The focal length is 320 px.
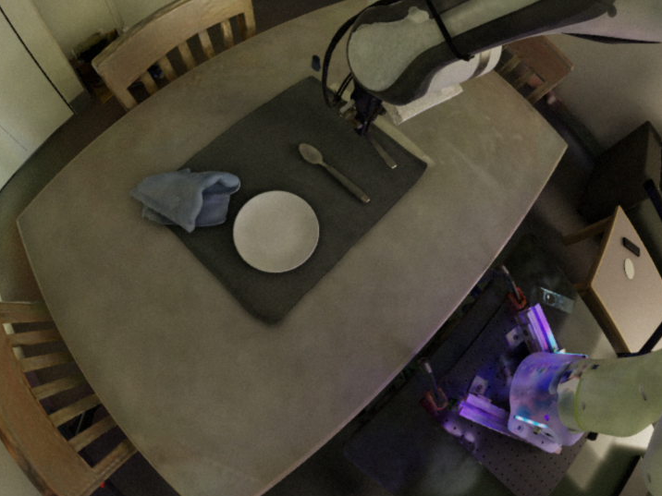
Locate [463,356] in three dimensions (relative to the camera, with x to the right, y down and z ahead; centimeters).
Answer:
(23.9, 19.7, 51.1)

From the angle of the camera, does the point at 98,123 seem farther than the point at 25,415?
Yes

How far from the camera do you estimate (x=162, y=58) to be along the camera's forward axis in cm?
58.3

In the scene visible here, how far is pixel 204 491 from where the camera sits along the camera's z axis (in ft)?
1.27

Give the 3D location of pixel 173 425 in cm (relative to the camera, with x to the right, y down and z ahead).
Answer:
(-25.9, 28.9, 41.5)

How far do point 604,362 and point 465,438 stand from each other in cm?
28.8

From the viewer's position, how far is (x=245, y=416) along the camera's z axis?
1.430ft

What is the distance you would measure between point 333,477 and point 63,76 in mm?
2399

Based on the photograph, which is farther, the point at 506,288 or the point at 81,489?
the point at 506,288

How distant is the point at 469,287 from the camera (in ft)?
1.75

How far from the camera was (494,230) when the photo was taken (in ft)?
1.88

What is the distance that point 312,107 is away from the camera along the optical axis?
23.56 inches

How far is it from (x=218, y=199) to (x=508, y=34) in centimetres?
47.1

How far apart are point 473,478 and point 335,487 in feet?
2.74

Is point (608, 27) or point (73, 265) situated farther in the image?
point (73, 265)

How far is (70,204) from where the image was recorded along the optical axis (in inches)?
19.27

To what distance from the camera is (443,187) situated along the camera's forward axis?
0.58 meters
